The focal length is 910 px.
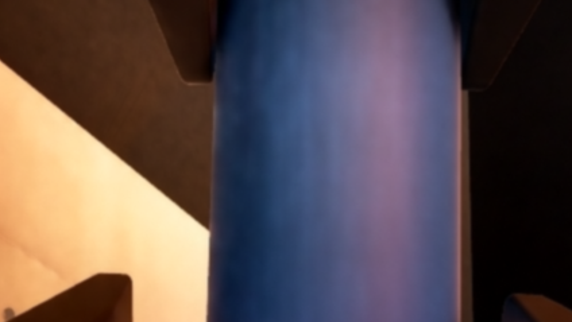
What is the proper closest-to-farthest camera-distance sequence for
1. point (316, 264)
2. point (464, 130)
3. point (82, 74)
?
point (316, 264) → point (82, 74) → point (464, 130)

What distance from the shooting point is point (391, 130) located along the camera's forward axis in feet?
0.355

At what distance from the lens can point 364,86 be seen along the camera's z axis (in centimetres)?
10.8

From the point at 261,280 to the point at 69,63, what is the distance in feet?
0.639

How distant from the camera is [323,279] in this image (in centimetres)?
10.4

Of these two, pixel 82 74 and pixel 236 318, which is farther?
pixel 82 74

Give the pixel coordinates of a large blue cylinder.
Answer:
(319, 58)

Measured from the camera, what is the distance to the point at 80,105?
0.938ft

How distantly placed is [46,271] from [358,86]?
161mm

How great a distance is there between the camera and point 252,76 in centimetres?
11.2

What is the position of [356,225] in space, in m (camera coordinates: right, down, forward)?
(0.008, 0.007, 0.105)

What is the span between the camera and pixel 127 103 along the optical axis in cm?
30.3

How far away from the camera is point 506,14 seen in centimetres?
11.5

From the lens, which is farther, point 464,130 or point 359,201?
point 464,130

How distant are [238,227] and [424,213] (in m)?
0.022

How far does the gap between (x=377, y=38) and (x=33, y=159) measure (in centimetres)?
17.2

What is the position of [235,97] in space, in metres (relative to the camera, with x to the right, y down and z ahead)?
(-0.006, -0.008, 0.114)

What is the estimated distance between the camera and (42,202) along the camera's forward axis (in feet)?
0.851
